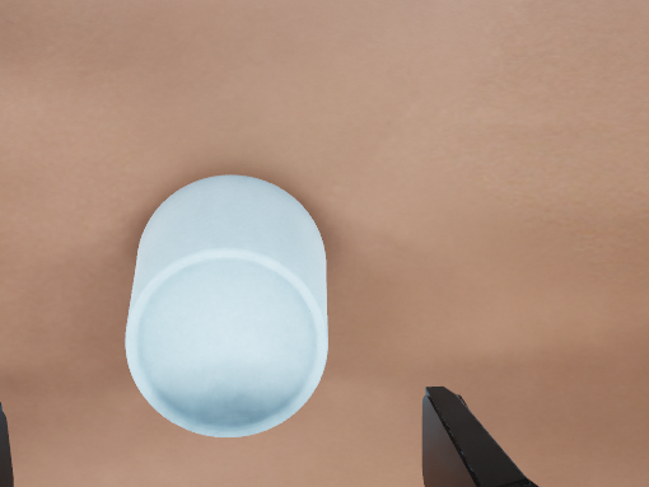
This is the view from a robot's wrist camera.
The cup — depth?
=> About 20.8 cm.
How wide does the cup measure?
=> 5.7 cm or so.
